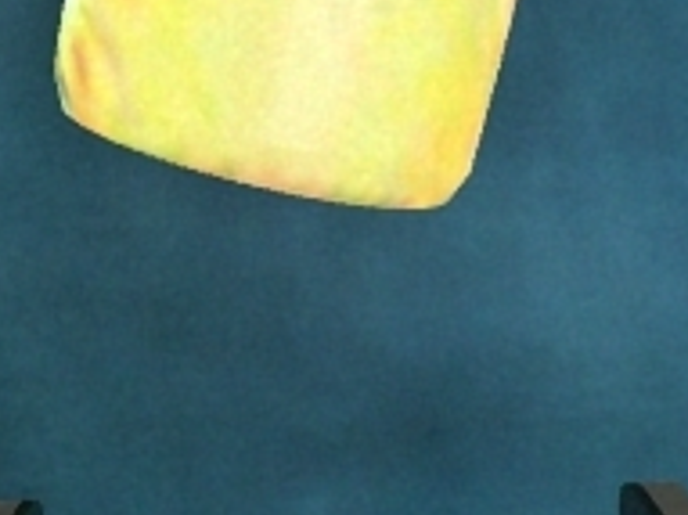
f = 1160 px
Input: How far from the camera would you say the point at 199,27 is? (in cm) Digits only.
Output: 13.3
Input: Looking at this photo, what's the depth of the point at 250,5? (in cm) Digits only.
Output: 13.1
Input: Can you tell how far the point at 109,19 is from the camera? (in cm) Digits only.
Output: 13.8
